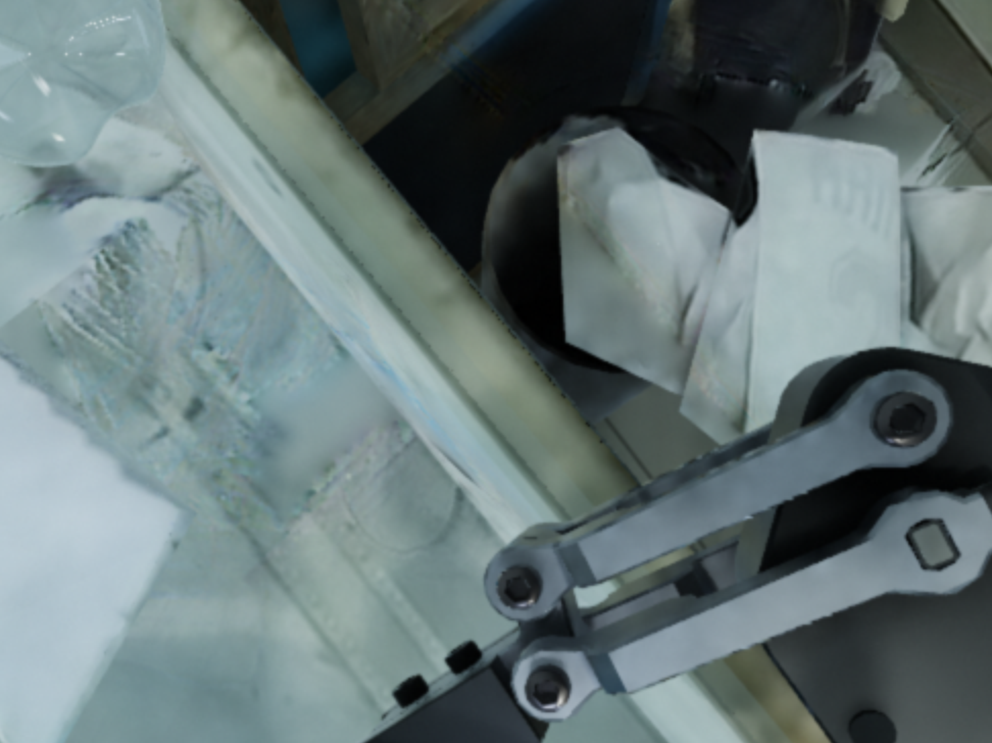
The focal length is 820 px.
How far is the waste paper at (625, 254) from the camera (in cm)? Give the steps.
Actual size ≈ 10.5 cm
Edge pixels: (559, 236), (715, 279)
Size in the image = √((715 − 559)² + (279 − 236)²) = 162 px
Distance from the camera = focal length × actual size / size in the image = 820 × 10.5 / 162 = 53.1 cm
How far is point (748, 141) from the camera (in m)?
0.94
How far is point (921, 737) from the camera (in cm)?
9.1
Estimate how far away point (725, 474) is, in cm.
8.9
